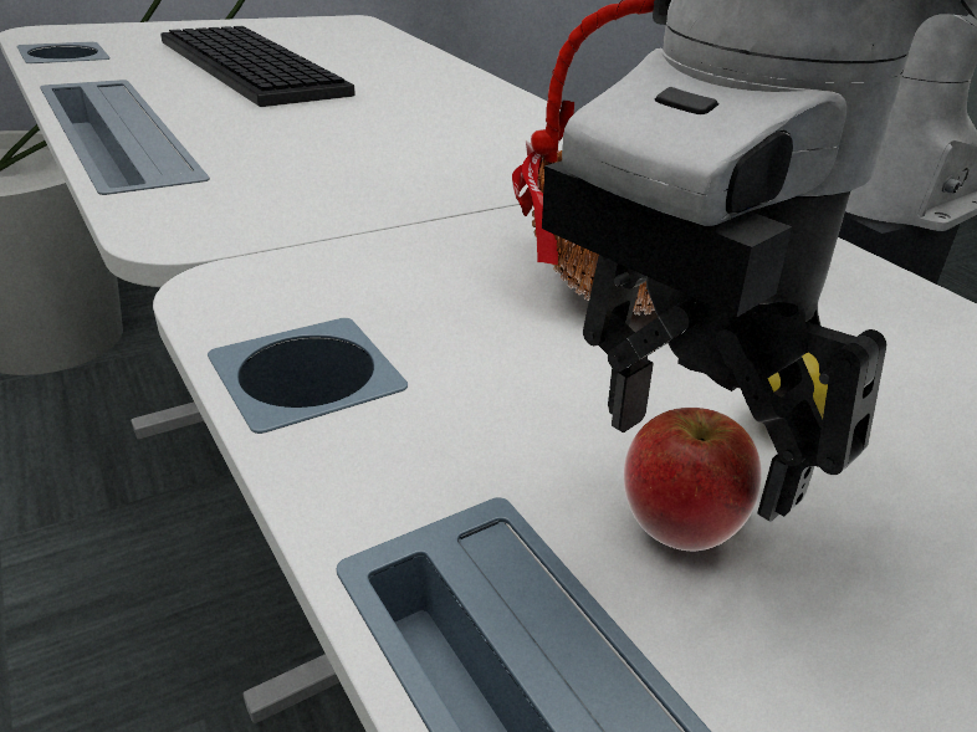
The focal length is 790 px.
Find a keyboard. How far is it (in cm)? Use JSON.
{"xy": [228, 56], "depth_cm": 107.6}
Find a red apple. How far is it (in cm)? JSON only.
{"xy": [683, 498], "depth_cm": 37.3}
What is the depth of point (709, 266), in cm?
25.8
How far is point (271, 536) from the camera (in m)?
0.406
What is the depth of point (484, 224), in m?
0.739
